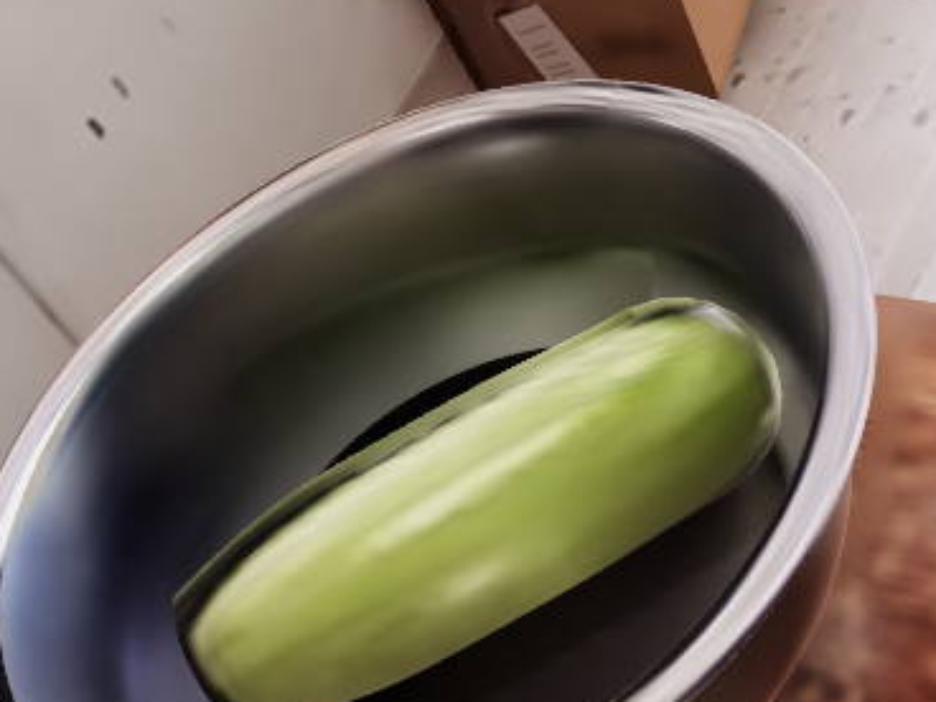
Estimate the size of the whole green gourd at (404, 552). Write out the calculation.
Physical size: about 18.3 cm
Opposite edges: (192, 671), (768, 351)
Apparent size = sqrt((768 - 192)^2 + (671 - 351)^2) = 659 px
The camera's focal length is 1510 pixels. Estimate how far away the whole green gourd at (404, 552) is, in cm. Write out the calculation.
Distance from the camera = focal length * physical size / apparent size = 1510 * 18.3 / 659 = 41.9 cm
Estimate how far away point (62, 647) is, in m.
0.438
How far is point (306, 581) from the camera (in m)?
0.412
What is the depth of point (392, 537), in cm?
41.1
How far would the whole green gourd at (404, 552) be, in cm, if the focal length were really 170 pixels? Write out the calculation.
Distance from the camera = focal length * physical size / apparent size = 170 * 18.3 / 659 = 4.7 cm
